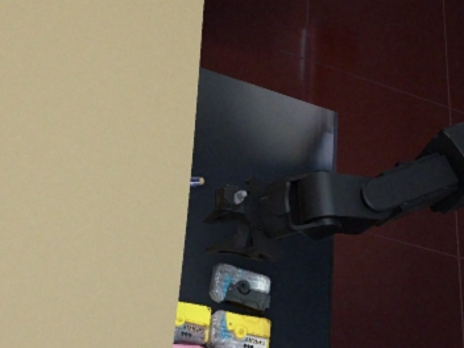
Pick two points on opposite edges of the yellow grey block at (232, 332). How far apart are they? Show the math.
True size ≈ 9.4 cm
Edges: (208, 328), (268, 339)
Size in the image = sqrt((268 - 208)^2 + (339 - 328)^2) = 61 px
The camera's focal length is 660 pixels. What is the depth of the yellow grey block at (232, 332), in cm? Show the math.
Depth = focal length * true size / size in the image = 660 * 9.4 / 61 = 101.7 cm
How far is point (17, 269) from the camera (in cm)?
41.6
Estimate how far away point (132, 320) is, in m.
0.43
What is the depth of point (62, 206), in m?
0.44
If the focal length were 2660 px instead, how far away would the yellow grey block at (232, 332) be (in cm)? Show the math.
Depth = focal length * true size / size in the image = 2660 * 9.4 / 61 = 409.9 cm
